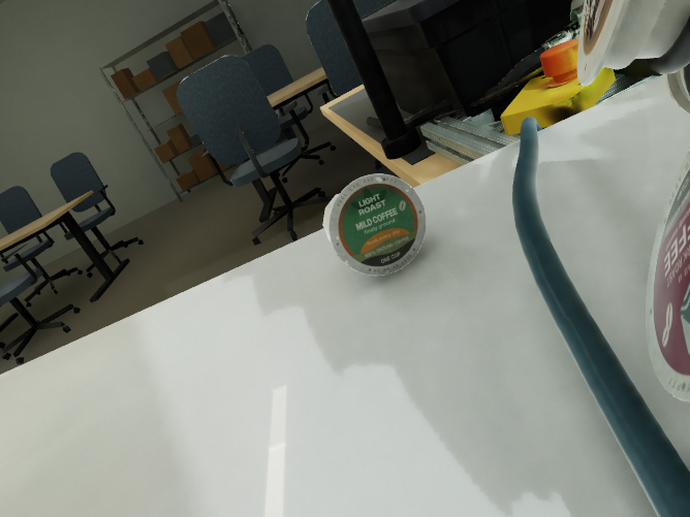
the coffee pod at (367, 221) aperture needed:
0.05 m
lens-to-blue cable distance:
0.09 m
